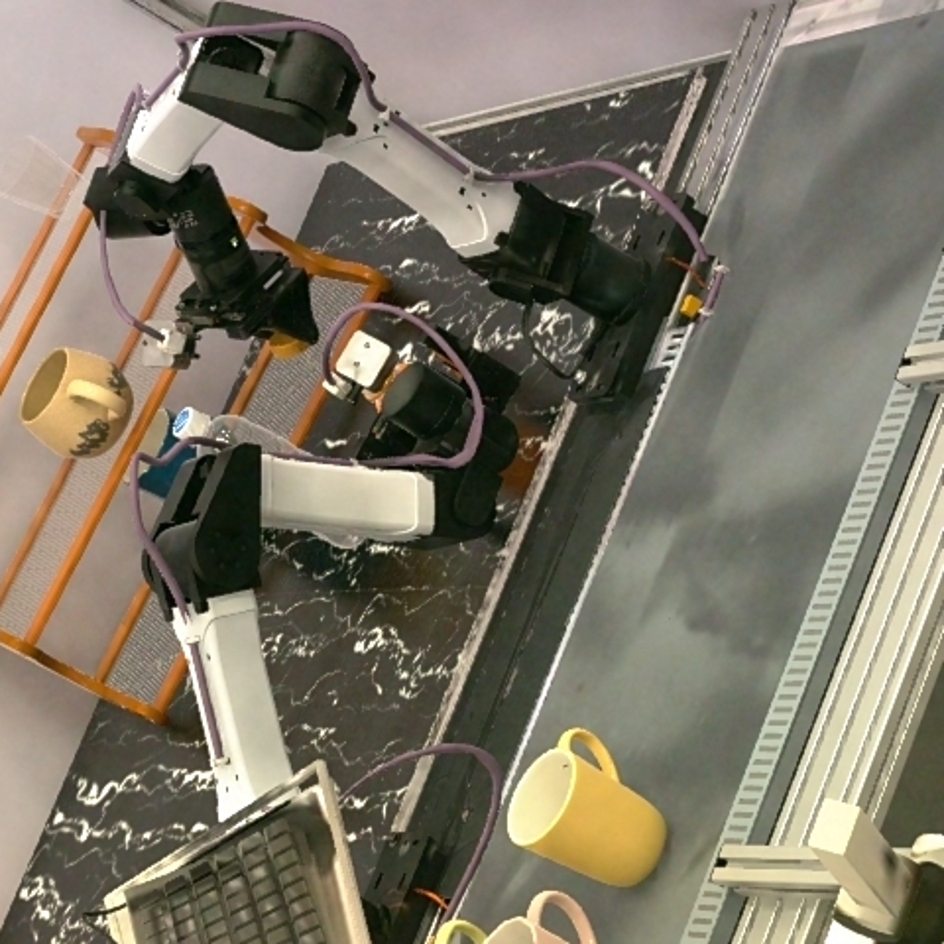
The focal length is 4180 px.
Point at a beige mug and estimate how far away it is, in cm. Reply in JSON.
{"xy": [81, 398], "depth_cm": 406.9}
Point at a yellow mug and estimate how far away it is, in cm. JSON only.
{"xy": [539, 821], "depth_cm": 324.4}
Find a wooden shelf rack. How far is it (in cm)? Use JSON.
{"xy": [71, 498], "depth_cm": 414.7}
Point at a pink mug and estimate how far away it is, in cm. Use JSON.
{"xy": [531, 925], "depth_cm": 310.7}
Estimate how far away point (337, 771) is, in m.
3.75
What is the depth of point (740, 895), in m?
3.13
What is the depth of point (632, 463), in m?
3.56
